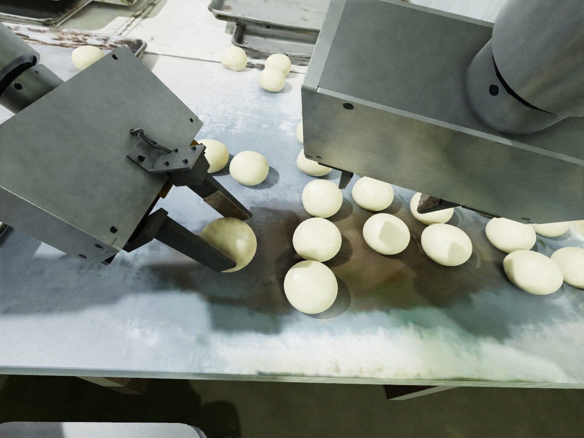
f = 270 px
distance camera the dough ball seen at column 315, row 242 Close to 32.2 cm.
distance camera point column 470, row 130 Close to 9.8 cm.
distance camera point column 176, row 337 Close to 27.4 cm.
